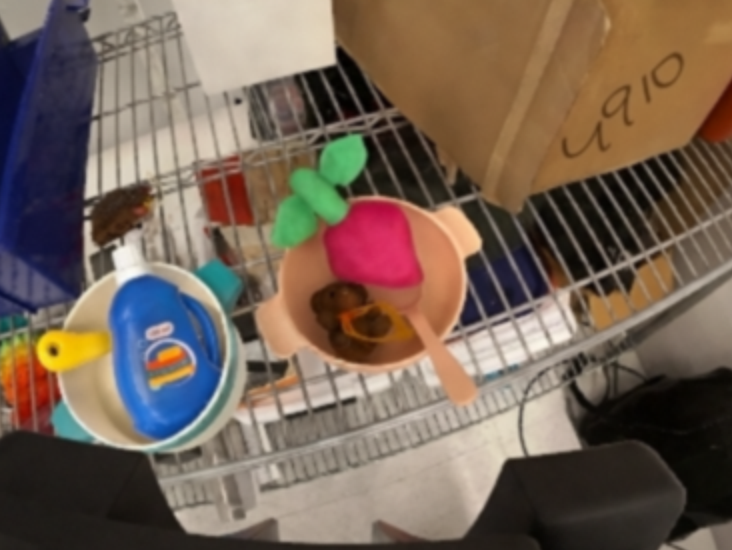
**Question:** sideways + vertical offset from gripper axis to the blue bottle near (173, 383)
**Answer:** 9.3cm left / 2.9cm down.

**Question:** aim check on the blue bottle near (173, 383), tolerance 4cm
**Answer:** Nope.

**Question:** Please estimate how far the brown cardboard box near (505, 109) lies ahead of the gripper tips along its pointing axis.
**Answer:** ~21.7cm.

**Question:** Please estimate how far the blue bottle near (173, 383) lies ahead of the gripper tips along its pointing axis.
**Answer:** ~13.0cm.

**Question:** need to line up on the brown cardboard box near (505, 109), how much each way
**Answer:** 12.0cm right / 13.0cm up.

